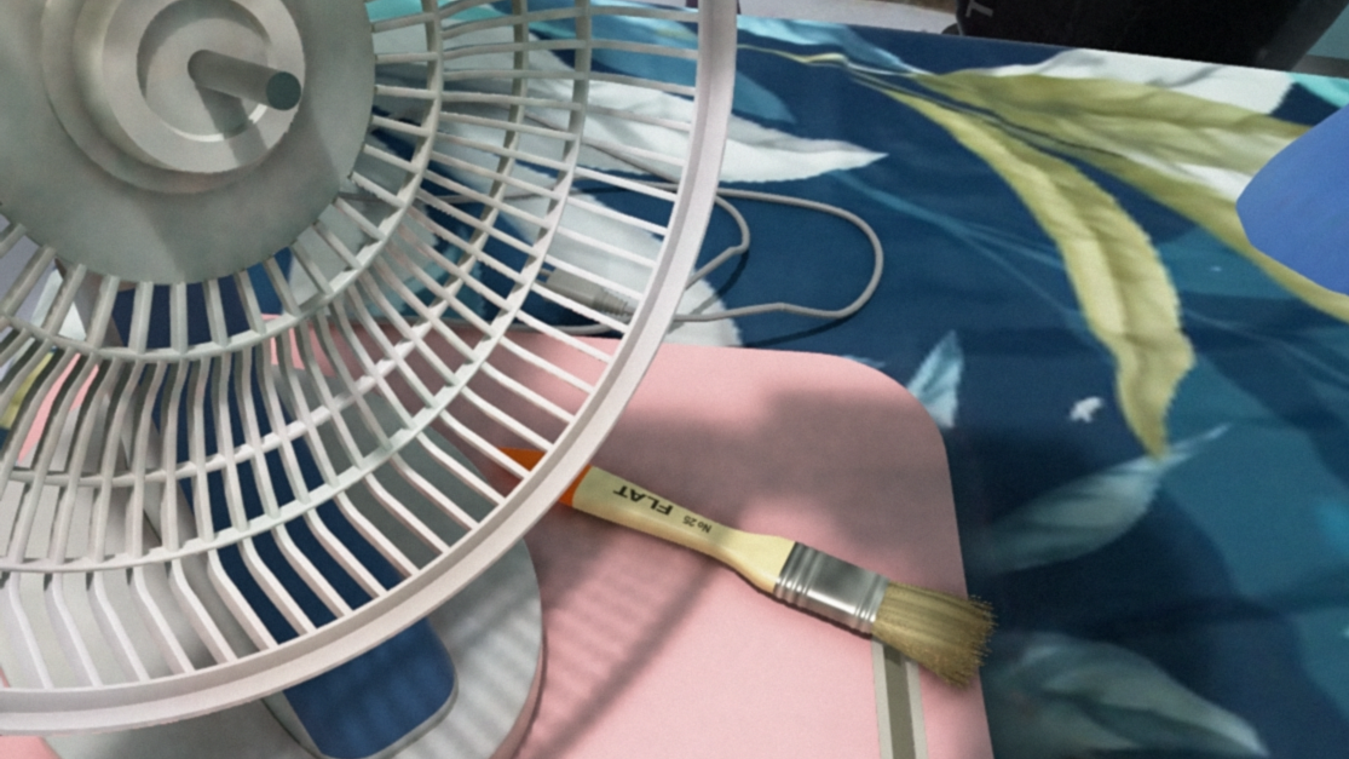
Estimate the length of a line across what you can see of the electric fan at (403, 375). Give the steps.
True size ≈ 16.4 cm
Edge pixels: (4, 375), (644, 375)
Size in pixels = 644 − 4 = 640 px
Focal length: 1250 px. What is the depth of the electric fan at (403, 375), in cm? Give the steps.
Depth = focal length × true size ÷ size in pixels = 1250 × 16.4 ÷ 640 = 32.0 cm
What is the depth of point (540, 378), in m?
0.576
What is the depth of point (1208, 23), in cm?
115.5
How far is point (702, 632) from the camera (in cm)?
49.6
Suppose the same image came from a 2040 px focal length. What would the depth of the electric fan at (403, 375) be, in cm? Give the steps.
Depth = focal length × true size ÷ size in pixels = 2040 × 16.4 ÷ 640 = 52.3 cm
